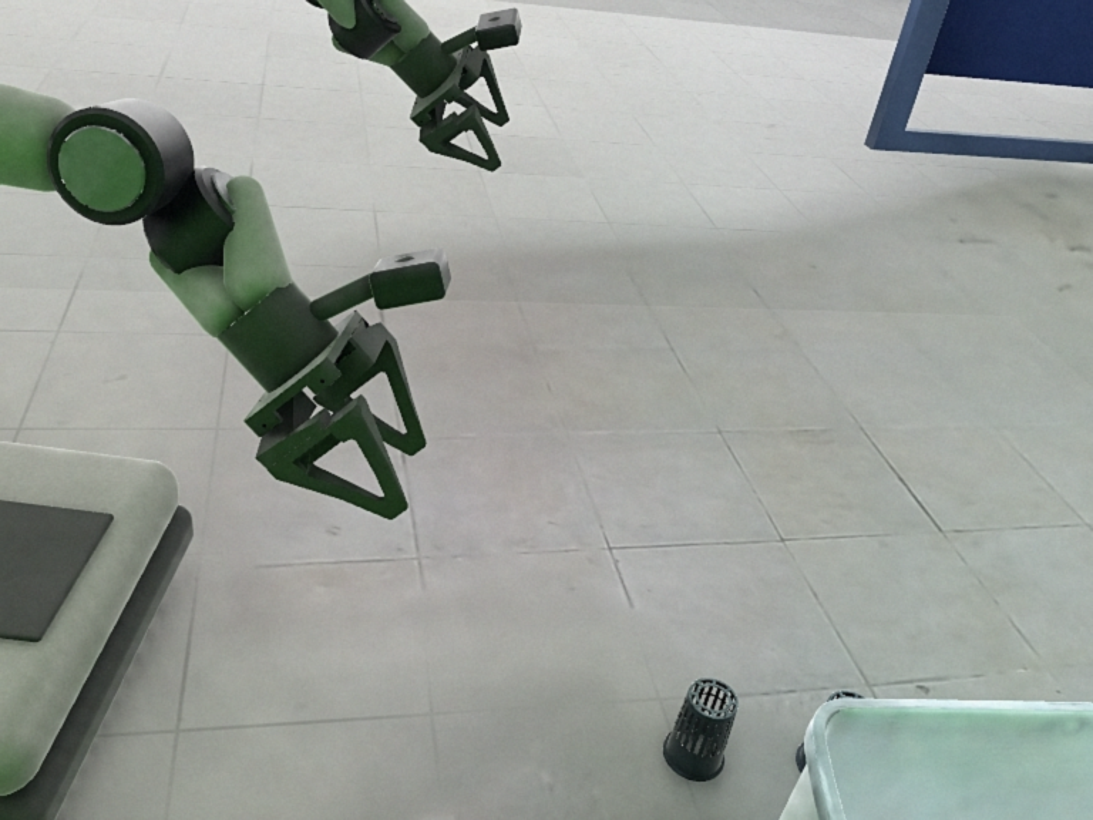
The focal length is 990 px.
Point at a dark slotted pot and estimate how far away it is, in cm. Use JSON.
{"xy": [682, 760], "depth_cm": 122.7}
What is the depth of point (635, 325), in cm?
217.2
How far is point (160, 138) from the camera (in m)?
0.548
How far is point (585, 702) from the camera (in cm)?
130.7
